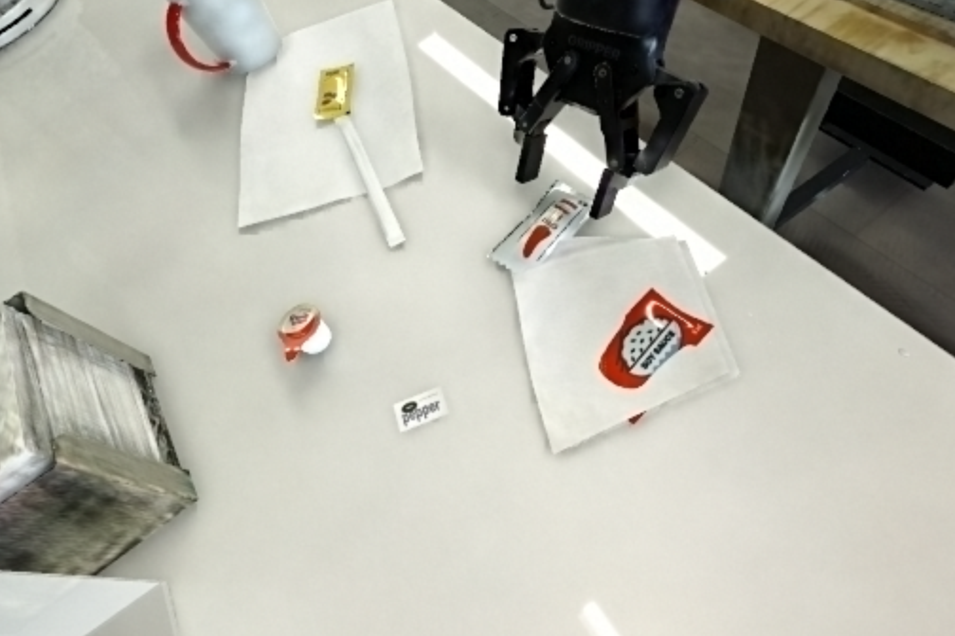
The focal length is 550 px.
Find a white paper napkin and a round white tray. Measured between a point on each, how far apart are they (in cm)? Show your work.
White paper napkin: at (590, 286), depth ≈ 38.5 cm
Round white tray: at (16, 27), depth ≈ 79.4 cm
Gap across the image ≈ 83.3 cm
Depth gap = 79.4 - 38.5 = 40.9 cm
Total distance = sqrt(gap across the image^2 + depth gap^2) = sqrt(83.3^2 + 40.9^2) = 92.8 cm
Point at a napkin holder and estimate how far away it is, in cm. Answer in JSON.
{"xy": [103, 485], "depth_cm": 31.1}
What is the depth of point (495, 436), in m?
0.352
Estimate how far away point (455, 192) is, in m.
0.463
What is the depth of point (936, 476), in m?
0.288
